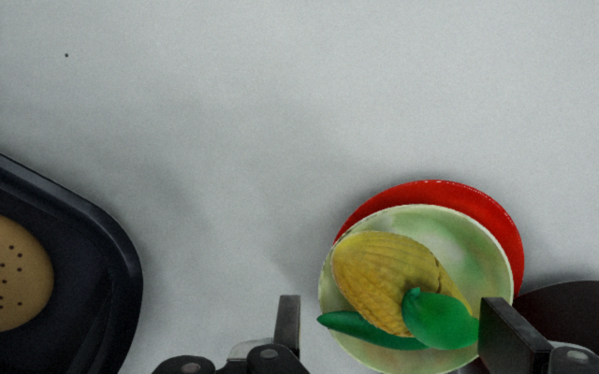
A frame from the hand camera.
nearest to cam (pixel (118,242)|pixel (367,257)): pixel (367,257)
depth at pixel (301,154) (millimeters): 232
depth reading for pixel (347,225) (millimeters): 232
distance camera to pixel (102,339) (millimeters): 230
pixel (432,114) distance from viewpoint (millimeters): 224
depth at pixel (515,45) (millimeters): 213
